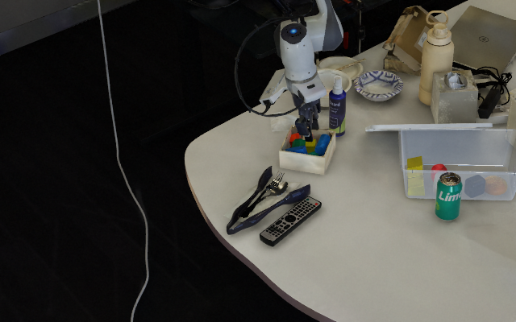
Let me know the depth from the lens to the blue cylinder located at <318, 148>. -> 2.90 meters
